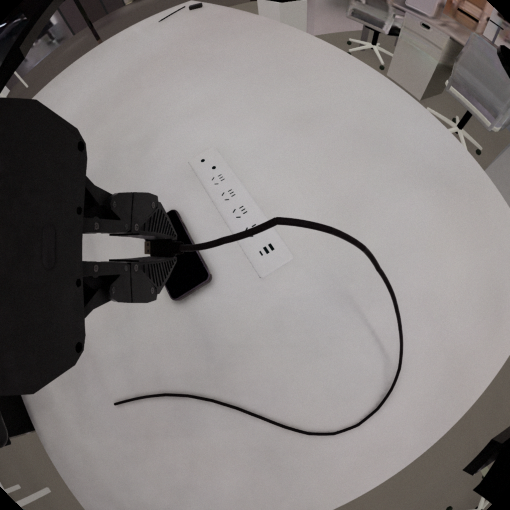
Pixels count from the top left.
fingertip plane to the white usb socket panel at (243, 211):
0.208 metres
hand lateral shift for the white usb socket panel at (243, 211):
right by 0.055 metres
